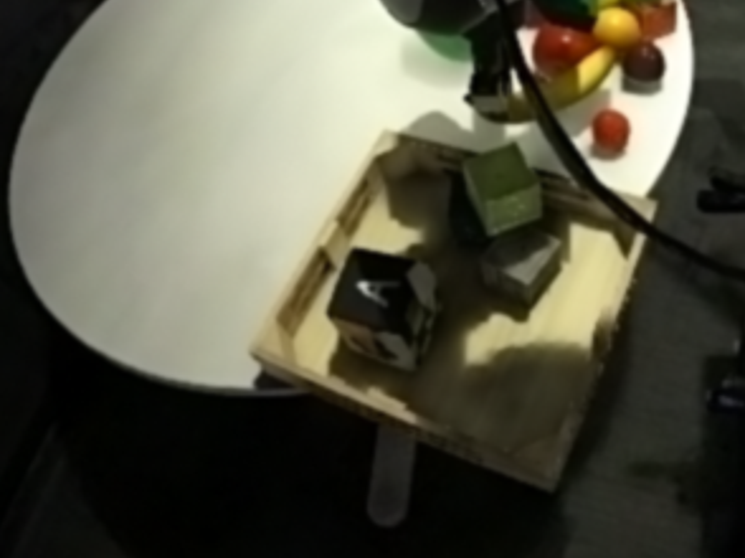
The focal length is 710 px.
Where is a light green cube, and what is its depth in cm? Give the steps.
Pixel: (513, 199)
Endpoints: (489, 150), (517, 225)
Size in pixels = sqrt((517 - 489)**2 + (225 - 150)**2) = 80 px
Physical size ~ 7.4 cm
Depth = focal length * physical size / size in pixels = 710 * 7.4 / 80 = 65.7 cm
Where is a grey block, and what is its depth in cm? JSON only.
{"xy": [541, 262], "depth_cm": 63.5}
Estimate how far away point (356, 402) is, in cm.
59.9
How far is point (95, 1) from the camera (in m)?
1.300
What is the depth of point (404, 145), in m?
0.745
